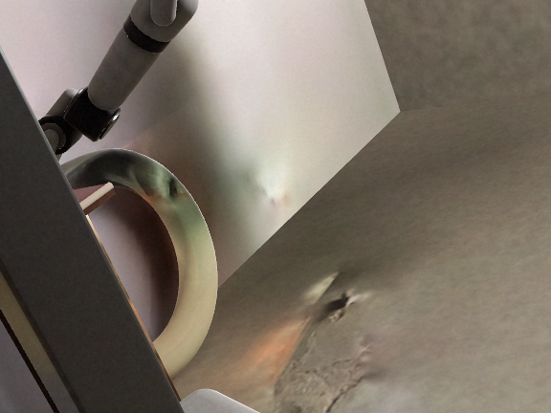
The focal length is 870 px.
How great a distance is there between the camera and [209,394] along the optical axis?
4.659 feet

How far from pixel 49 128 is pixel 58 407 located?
427 millimetres

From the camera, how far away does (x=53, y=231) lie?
0.887 metres

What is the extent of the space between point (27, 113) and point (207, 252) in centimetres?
114.3

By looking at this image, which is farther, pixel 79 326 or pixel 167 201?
pixel 167 201

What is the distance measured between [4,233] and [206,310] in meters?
1.118

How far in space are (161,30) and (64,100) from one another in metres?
0.201

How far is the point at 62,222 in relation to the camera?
0.891 m

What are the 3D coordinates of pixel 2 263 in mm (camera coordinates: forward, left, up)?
(860, 266, -55)

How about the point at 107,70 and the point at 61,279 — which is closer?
the point at 61,279

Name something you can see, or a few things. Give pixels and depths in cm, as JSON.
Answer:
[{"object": "large oval ring", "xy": [82, 173], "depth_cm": 178.0}]

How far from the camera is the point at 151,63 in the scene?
3.904ft

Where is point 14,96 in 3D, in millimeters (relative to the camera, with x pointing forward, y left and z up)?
(850, 251, 106)

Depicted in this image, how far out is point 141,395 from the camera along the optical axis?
96.6 cm

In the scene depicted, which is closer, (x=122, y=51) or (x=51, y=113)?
(x=122, y=51)

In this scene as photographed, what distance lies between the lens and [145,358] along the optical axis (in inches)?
37.97

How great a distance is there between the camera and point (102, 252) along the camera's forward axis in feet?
3.025

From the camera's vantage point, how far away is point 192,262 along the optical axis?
197.4 cm
